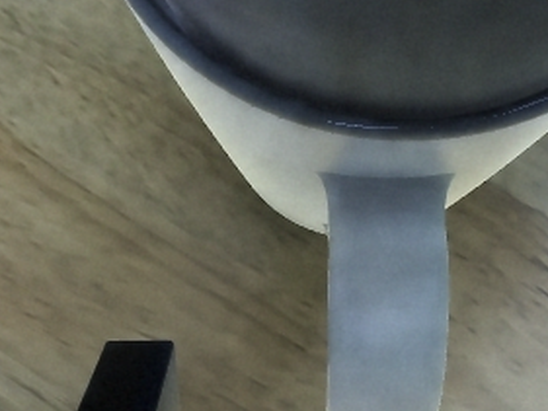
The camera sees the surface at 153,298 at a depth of 23.4 centimetres.
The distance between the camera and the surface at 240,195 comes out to 23.8 centimetres.
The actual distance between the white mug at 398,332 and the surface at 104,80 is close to 14.3 centimetres.
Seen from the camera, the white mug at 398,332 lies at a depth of 12.6 centimetres.
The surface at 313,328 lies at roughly 23.1 centimetres from the camera.
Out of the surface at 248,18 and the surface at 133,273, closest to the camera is the surface at 248,18.
